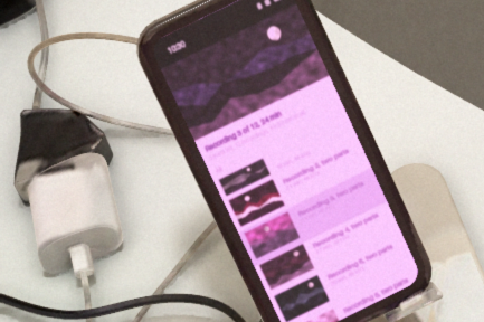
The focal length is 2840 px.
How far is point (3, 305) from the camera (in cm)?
140.8
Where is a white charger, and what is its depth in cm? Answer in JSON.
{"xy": [76, 225], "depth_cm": 140.0}
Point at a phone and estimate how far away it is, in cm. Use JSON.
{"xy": [291, 218], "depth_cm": 127.4}
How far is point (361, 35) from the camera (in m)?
1.88
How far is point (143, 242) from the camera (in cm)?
141.6
